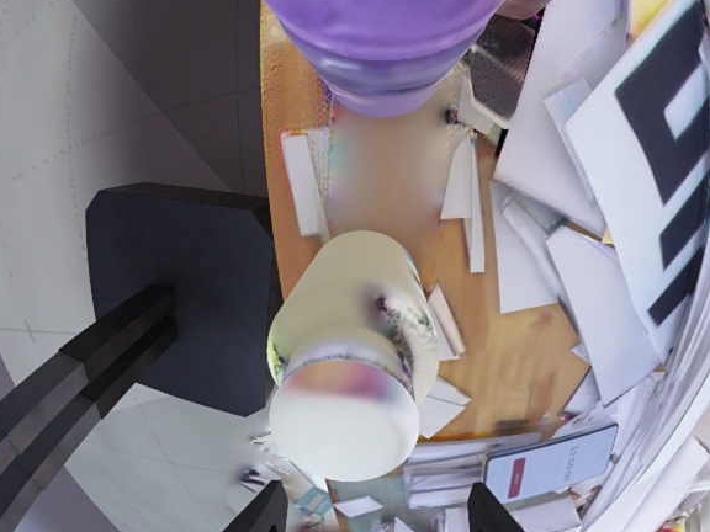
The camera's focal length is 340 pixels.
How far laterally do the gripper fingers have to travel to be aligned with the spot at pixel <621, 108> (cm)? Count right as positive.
15.1
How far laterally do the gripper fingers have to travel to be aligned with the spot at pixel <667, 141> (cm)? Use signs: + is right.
19.9
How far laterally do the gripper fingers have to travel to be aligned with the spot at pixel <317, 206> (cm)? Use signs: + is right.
-4.3
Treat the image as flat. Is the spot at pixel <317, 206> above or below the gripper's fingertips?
above
